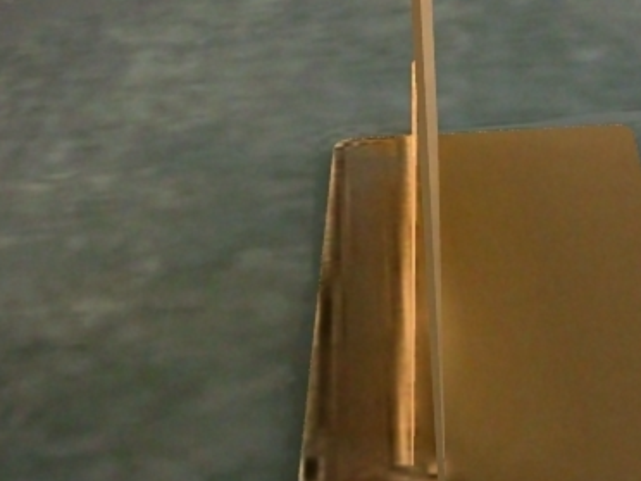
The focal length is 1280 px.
Tell me the distance from the viewpoint to the spot at pixel 357,207. (Unit: cm) ~37.5 cm
So how far away from us is the spot at pixel 76,293 in this picture? (Unit: cm) ~35.9 cm
How far do you reckon the spot at pixel 40,52 is from the spot at pixel 92,104? (Unit: cm) ~4.7 cm
distance camera the spot at pixel 245,273
(Unit: cm) ~36.0 cm
